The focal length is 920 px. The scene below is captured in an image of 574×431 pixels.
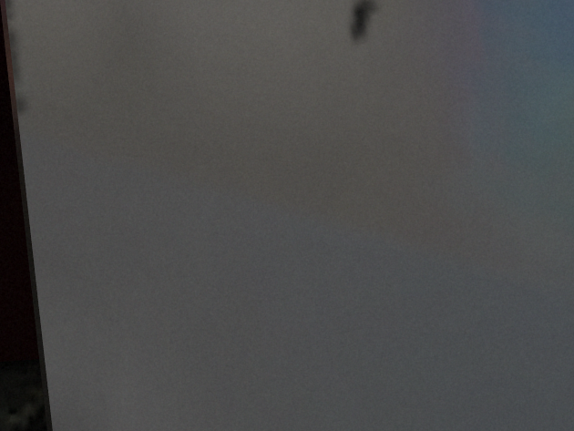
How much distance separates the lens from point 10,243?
95.6 cm

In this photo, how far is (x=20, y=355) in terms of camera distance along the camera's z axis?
0.95 m

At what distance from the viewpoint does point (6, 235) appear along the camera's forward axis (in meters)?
0.96

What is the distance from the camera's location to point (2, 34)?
0.97m

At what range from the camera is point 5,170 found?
3.158ft

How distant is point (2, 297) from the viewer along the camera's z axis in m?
0.95

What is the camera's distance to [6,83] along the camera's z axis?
97.0 centimetres
